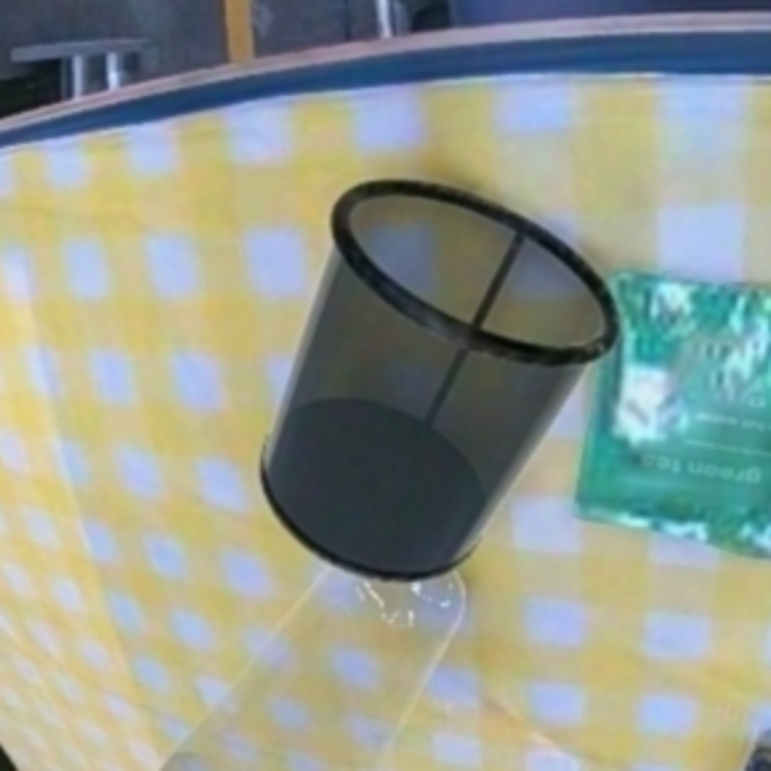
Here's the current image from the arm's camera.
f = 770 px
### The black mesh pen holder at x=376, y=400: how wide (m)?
roughly 0.076m

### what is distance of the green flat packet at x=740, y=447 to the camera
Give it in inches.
Estimated at 10.1in.

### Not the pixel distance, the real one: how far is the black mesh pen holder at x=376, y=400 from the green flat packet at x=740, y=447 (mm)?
It's about 136mm.

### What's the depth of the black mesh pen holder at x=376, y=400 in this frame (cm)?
19.8cm from the camera.

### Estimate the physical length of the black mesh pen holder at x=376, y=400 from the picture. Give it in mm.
Looks like 126mm.

